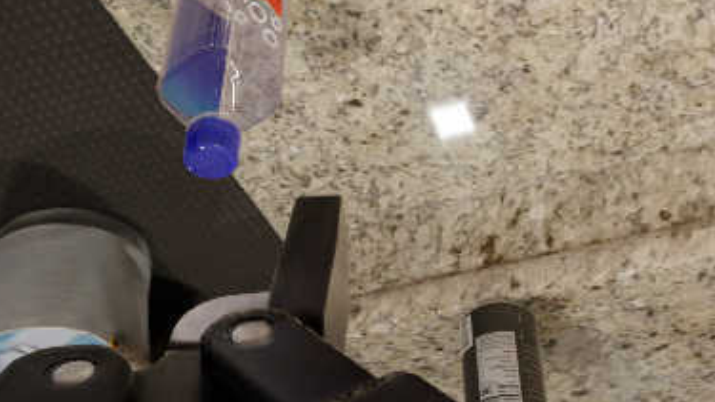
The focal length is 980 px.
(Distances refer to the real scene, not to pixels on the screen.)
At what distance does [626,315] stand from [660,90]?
198 mm

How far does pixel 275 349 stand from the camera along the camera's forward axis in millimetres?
112

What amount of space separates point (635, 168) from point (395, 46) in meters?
0.256

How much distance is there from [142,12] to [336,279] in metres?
0.620

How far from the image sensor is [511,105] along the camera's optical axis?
0.795m

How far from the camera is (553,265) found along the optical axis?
0.809m

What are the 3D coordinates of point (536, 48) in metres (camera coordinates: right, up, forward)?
(0.139, 0.118, 0.744)

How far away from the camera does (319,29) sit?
0.733 m

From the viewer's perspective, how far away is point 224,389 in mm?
111

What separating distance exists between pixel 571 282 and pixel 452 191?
14.7cm

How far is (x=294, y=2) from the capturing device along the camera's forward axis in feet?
2.339

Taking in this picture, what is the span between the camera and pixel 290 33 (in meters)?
0.736

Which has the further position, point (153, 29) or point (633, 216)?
point (633, 216)

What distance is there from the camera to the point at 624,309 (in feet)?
2.708

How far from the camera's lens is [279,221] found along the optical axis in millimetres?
920

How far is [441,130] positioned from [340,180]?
108 millimetres

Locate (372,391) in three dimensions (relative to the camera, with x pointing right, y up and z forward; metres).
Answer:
(0.002, -0.018, 0.097)

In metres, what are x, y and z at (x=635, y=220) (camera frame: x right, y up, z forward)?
(0.237, -0.017, 0.814)

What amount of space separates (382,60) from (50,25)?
1.274 m
